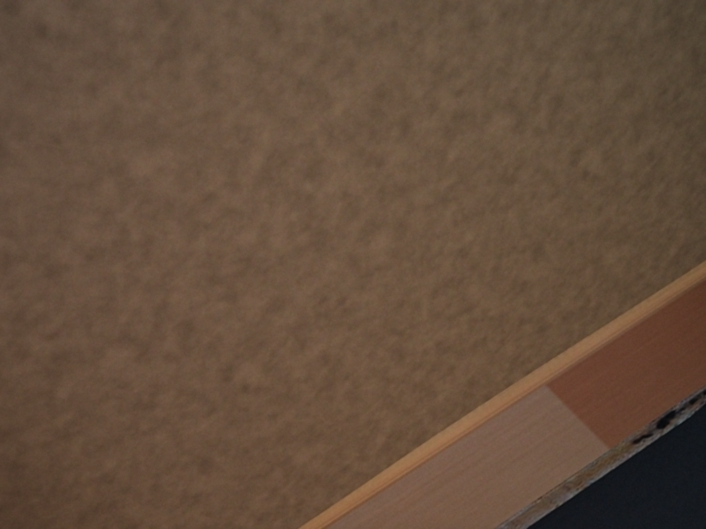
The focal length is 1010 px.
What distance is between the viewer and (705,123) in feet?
1.122

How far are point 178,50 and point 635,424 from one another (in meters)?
0.204

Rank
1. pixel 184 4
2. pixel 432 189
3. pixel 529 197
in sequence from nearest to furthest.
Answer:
pixel 184 4 → pixel 432 189 → pixel 529 197

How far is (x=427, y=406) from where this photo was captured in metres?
0.352

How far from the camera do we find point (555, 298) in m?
0.354

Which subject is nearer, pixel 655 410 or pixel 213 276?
pixel 213 276

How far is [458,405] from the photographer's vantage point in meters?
0.361

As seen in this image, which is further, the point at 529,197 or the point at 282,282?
the point at 529,197

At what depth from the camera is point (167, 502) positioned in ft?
1.026

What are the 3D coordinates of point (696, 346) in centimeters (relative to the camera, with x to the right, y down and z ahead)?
(12.1, 2.9, 36.0)

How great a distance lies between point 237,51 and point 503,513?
0.589ft

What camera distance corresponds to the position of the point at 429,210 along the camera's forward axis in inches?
11.91

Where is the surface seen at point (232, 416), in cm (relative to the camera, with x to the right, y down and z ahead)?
(-3.7, 4.6, 30.7)

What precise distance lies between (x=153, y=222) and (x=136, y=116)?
3.0 cm

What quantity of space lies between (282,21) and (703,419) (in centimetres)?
23.2

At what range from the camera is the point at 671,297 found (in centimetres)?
37.8

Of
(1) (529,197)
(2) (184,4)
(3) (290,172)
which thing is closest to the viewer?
(2) (184,4)

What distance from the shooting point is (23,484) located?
0.280 meters

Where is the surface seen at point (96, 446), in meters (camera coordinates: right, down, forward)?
(-0.073, 0.052, 0.286)

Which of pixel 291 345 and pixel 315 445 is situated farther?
pixel 315 445

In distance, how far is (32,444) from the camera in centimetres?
27.4

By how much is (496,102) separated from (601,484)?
157 mm

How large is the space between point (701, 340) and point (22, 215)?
239 mm
